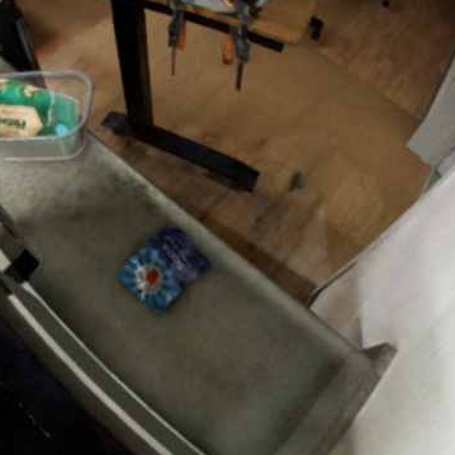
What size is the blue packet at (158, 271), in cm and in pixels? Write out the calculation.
Real span: about 9.6 cm
Edge pixels: (136, 293), (190, 243)
Span in the image = sqrt((190 - 136)^2 + (293 - 243)^2) = 74 px
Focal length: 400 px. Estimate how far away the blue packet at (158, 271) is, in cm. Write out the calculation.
Depth = focal length * real span / span in the image = 400 * 9.6 / 74 = 51.9 cm
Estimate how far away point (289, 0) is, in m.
0.855
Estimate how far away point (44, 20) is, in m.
2.041
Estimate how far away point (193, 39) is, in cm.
197.6
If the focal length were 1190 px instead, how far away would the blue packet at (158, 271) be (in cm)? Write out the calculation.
Depth = focal length * real span / span in the image = 1190 * 9.6 / 74 = 154.4 cm
